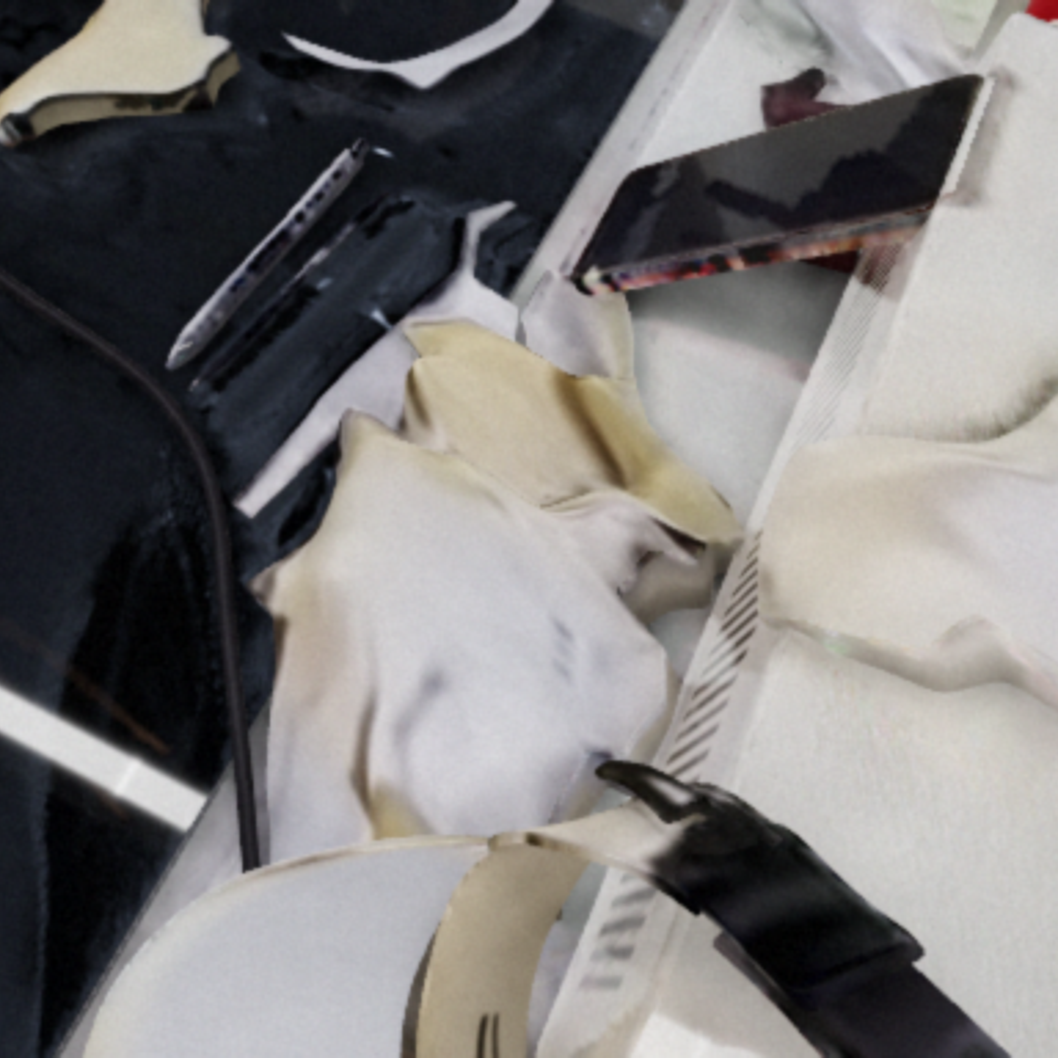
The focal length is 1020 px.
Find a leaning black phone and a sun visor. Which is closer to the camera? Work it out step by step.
Leaning black phone: pixel (734, 216), depth ≈ 39.7 cm
Sun visor: pixel (833, 979), depth ≈ 16.9 cm
Compare the depths: 16.9 < 39.7
Answer: sun visor
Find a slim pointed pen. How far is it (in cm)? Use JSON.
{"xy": [254, 274], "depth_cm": 41.2}
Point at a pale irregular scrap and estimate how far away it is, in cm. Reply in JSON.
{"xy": [362, 378], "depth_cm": 40.5}
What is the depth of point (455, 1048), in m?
0.279
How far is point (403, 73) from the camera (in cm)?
45.6
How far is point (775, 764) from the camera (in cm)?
25.0
